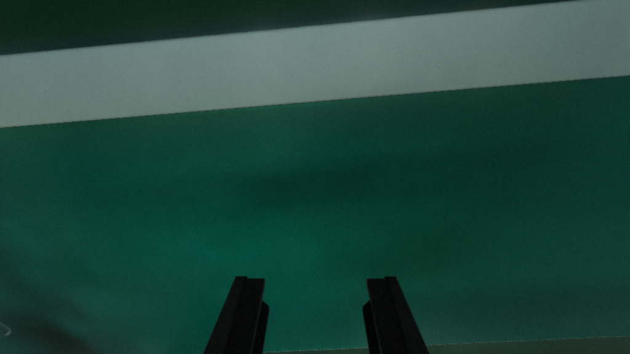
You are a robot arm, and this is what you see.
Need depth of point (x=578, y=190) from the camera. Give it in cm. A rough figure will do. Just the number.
20
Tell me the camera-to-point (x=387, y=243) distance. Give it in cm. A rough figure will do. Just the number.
23
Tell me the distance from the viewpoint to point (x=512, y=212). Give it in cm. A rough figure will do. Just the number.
21
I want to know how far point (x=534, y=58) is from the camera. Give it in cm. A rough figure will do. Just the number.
15
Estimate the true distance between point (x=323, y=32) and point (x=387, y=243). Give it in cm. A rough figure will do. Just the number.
17
